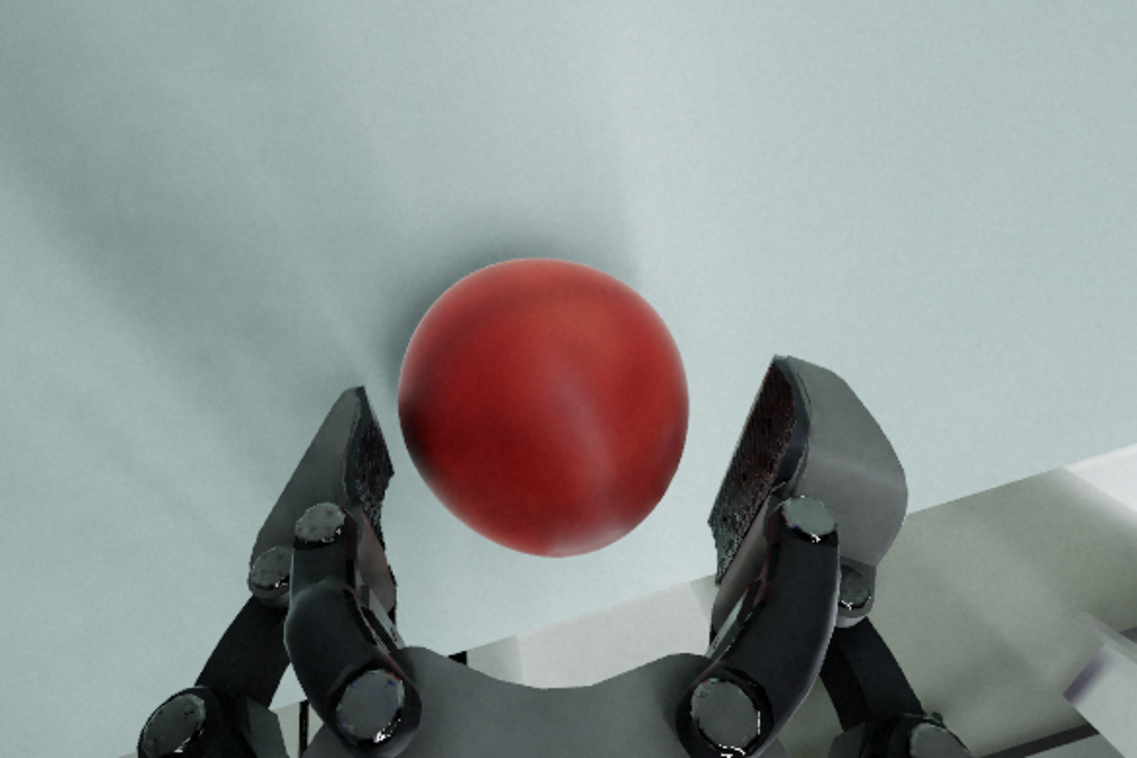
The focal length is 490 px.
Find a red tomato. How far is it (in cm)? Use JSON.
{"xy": [558, 444], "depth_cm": 9.5}
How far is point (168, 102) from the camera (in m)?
0.11
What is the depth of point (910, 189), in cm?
14.8
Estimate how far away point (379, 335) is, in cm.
14.4
